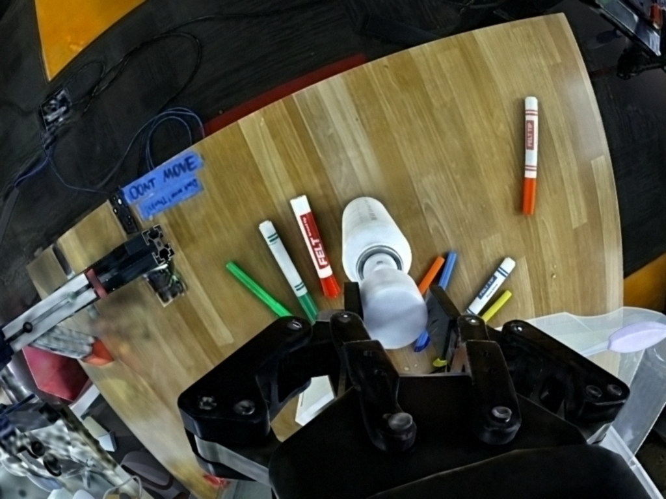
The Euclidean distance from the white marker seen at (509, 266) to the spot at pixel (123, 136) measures 1320 mm.
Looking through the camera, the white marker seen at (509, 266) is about 360 mm away.
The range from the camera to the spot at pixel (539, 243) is 365 mm.
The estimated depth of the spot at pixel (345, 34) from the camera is 948 mm.
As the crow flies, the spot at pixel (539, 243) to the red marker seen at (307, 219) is 288 mm.
